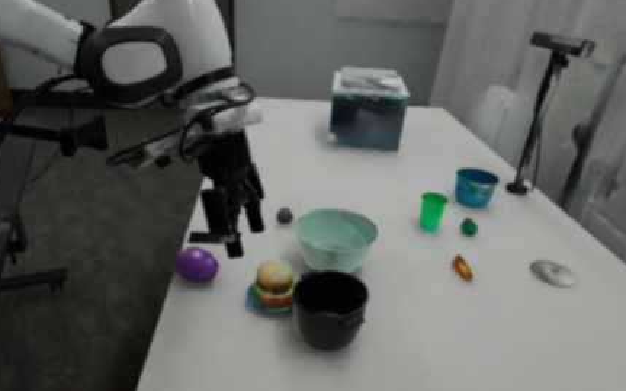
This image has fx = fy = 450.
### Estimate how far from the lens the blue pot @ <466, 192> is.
Close to 1168 millimeters.

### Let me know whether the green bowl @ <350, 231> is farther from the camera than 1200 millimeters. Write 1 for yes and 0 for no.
0

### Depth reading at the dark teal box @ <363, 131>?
About 1495 millimeters from the camera.

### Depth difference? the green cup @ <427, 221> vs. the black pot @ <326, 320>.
The green cup @ <427, 221> sits 397 millimeters further back.

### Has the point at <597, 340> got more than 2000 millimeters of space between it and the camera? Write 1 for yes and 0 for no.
0

